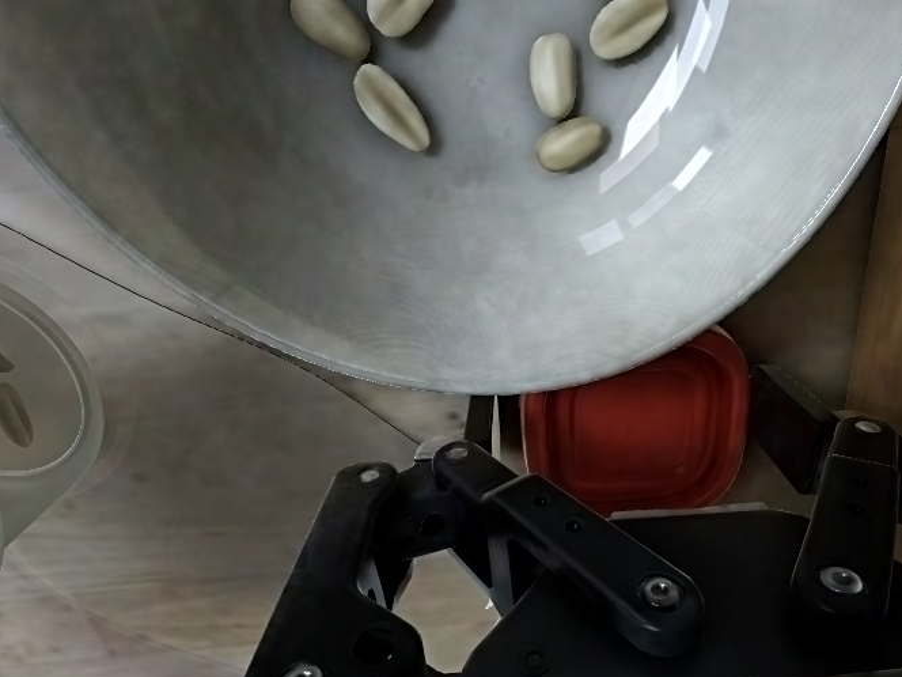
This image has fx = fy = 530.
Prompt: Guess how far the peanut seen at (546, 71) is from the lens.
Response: It's 11.5 centimeters away.

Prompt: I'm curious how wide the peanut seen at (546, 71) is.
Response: The peanut seen at (546, 71): about 1.0 centimeters.

